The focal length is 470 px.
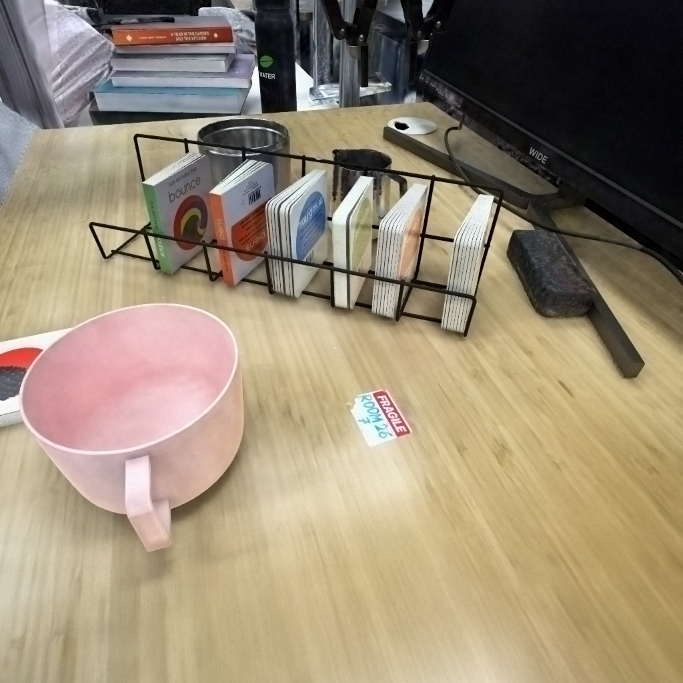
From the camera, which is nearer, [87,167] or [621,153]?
[621,153]

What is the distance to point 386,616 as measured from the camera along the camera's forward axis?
10.56 inches

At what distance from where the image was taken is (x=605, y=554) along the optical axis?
29.7cm

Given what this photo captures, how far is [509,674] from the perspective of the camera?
24.9cm

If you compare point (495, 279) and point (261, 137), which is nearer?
point (495, 279)

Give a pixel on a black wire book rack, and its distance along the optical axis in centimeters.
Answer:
(185,141), 50.5 centimeters

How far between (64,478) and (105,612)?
0.10 meters

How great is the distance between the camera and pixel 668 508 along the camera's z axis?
32.2 cm

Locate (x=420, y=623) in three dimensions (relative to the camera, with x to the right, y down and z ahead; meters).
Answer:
(0.044, 0.159, 0.266)

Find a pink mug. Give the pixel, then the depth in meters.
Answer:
[133, 386], 0.366 meters

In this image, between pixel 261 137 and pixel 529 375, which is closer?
pixel 529 375

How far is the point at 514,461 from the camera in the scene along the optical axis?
0.35m

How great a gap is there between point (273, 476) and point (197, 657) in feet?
0.37

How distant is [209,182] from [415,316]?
26.9 cm

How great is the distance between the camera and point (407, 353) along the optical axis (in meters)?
0.43

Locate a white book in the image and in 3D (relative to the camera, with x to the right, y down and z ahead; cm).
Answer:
(346, 244), at (0.4, -8.6, 41.7)

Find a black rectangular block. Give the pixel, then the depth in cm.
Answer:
[555, 286], 45.9 cm

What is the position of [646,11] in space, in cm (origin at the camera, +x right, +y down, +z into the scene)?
(29.7, -32.1, 46.0)

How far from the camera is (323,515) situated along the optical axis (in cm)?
31.2

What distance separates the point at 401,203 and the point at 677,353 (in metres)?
0.29

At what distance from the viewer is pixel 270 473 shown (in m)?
0.33
